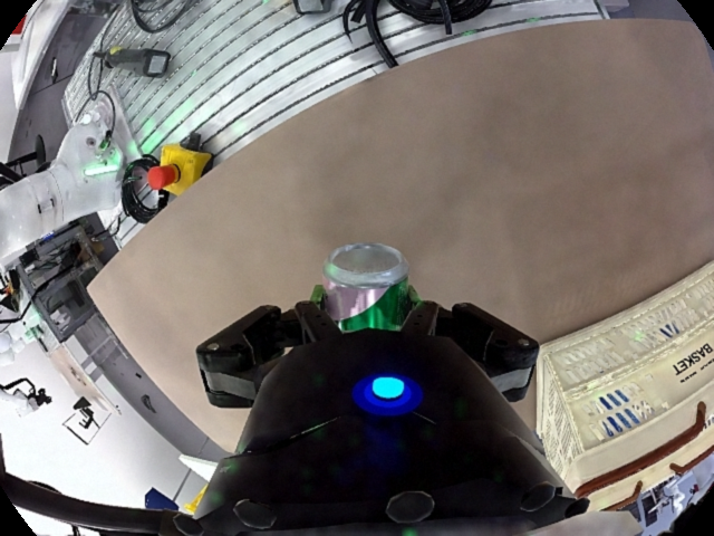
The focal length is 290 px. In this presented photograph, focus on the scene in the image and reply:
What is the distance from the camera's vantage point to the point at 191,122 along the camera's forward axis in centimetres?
37.7

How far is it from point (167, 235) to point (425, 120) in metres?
0.353

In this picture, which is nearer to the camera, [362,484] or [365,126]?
[362,484]

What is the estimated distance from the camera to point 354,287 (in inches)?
5.89

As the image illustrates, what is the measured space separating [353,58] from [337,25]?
0.057 metres

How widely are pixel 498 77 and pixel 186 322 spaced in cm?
53.1

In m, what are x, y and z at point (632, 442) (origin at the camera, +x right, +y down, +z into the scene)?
(0.256, 0.162, 0.142)

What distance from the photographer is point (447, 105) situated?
0.221 m

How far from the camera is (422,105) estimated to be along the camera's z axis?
22.5 centimetres

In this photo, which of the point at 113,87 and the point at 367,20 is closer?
the point at 367,20

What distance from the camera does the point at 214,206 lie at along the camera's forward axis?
0.306 metres

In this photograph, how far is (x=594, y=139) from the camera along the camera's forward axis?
19.9 centimetres

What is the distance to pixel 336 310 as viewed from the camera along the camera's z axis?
0.535ft

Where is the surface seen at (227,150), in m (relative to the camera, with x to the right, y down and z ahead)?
(-0.203, -0.184, 0.392)

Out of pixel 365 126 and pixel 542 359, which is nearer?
pixel 365 126

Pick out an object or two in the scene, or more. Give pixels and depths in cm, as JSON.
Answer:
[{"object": "thick black cable", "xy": [389, 65], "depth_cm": 29.2}]

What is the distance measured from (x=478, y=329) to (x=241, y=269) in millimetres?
296

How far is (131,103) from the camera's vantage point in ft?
1.206
